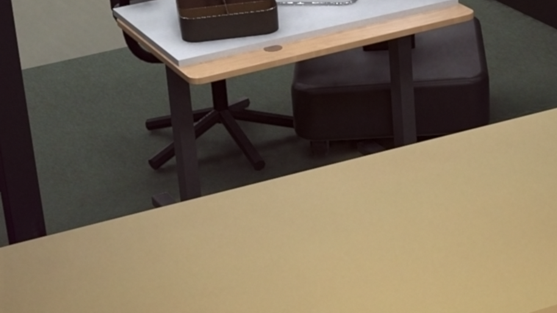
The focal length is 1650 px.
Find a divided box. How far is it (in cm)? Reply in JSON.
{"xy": [194, 10], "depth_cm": 429.1}
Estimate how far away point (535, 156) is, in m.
2.949
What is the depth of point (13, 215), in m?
3.076
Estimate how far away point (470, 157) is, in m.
2.966
